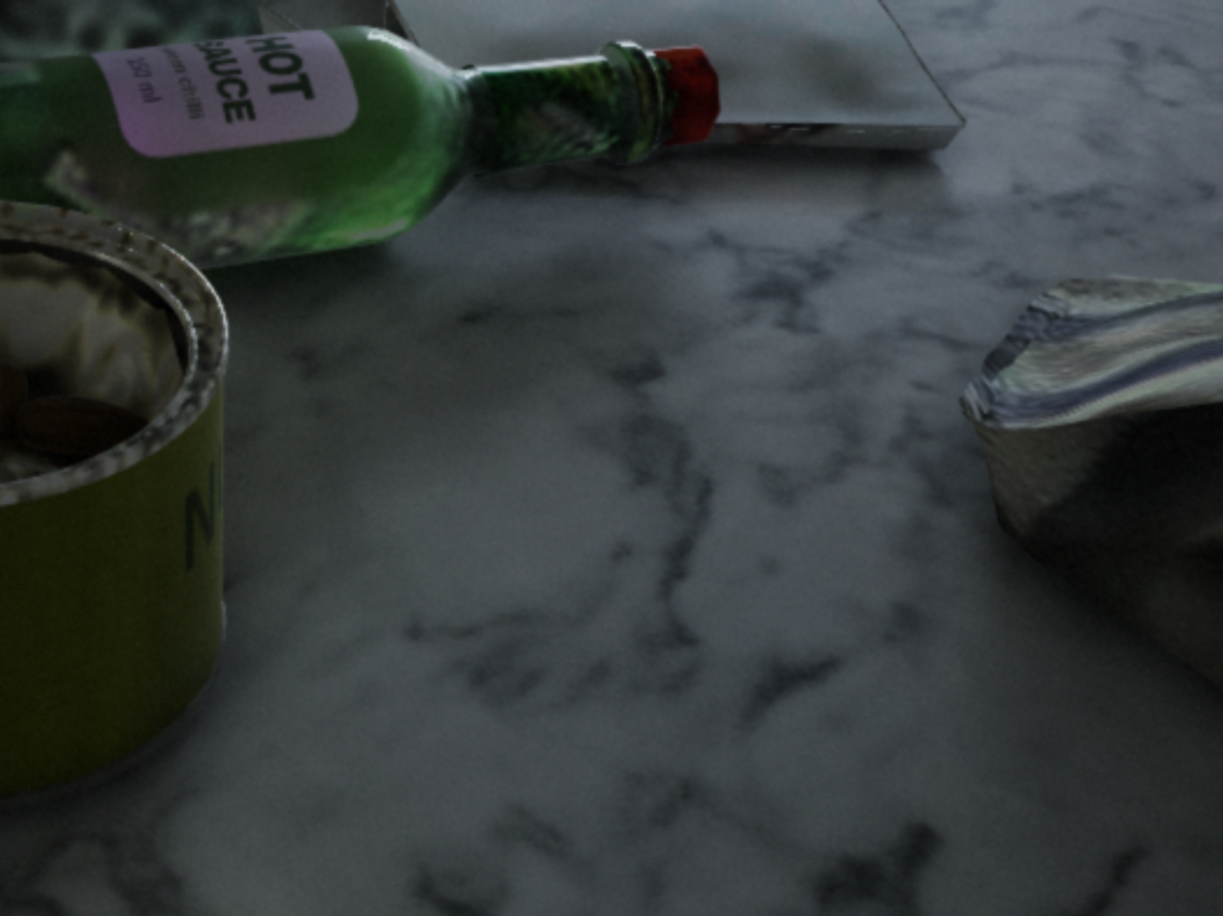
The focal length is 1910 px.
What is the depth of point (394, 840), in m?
0.297
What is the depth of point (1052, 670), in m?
0.338
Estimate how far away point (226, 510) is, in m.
0.361
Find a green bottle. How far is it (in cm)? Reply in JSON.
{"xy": [26, 129], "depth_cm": 38.5}
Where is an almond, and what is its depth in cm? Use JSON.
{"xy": [77, 417], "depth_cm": 30.6}
